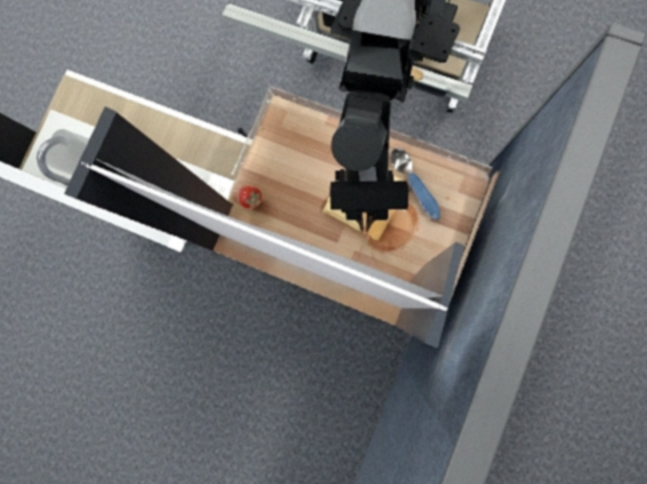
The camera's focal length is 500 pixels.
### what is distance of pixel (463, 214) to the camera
In this image, the depth of pixel (463, 214) is roughly 0.82 meters.

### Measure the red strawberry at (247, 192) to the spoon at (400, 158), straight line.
The spoon at (400, 158) lies at a distance from the red strawberry at (247, 192) of about 0.26 meters.

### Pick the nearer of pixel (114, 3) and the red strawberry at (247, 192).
Weighing pixel (114, 3) against the red strawberry at (247, 192) for camera distance, the nearer is the red strawberry at (247, 192).

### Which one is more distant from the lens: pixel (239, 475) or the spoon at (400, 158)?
Measured from the camera, the farther of pixel (239, 475) and the spoon at (400, 158) is pixel (239, 475).

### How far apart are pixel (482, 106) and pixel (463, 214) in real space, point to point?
The direct distance between pixel (482, 106) and pixel (463, 214) works out to 0.76 meters.

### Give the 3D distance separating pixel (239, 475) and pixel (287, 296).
Pixel (239, 475) and pixel (287, 296) sit about 0.50 meters from each other.

